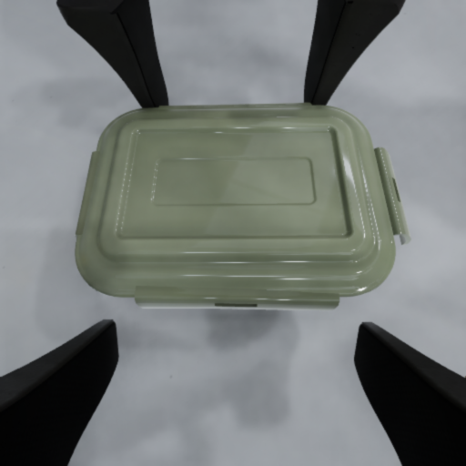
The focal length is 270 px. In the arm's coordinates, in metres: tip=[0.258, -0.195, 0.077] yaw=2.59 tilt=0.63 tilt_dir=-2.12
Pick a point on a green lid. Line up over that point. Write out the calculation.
Green lid: at (207, 179)
Spot straight below the gripper: (238, 340)
Gap right in the picture ≈ -0.014 m
Gap up in the picture ≈ 0.069 m
Picture right, in the arm's axes = (cos(yaw), sin(yaw)) = (cos(2.59), sin(2.59)) = (-0.852, 0.524)
Picture up, in the arm's axes = (-sin(yaw), cos(yaw)) = (-0.524, -0.852)
Move = gap right × picture right + gap up × picture up = -0.014 × (-0.852, 0.524) + 0.069 × (-0.524, -0.852) = (-0.024, -0.066) m
Goal = tip + move = (0.258, -0.195) + (-0.024, -0.066) = (0.234, -0.261) m
Length of the move = √((-0.024)² + (-0.066)²) = 0.070 m
Lined up to begin with (within 0.02 m)? 0.070 ≥ 0.02, so no
